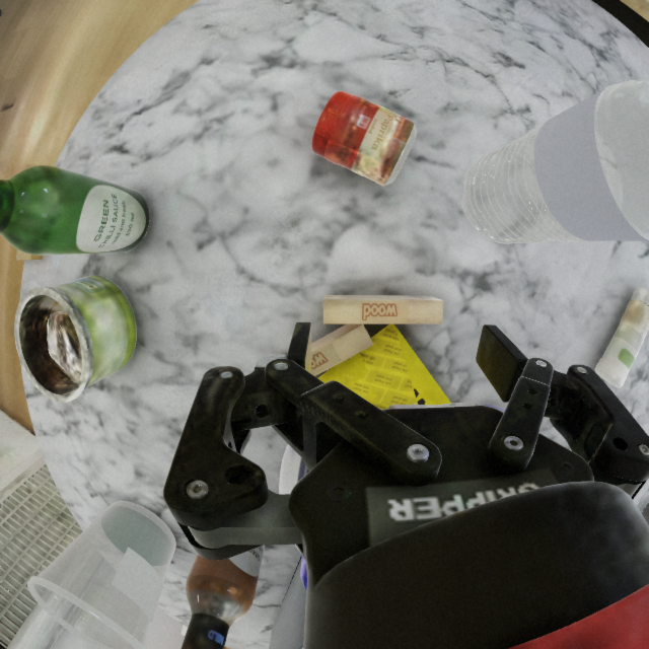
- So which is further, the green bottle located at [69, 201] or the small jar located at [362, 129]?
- the small jar
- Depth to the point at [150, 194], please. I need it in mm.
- 207 mm
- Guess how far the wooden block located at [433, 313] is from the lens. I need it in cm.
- 19.6 cm
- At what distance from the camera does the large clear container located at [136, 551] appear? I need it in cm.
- 20.8 cm
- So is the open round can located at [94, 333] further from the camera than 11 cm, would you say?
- yes
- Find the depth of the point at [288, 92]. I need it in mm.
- 192 mm
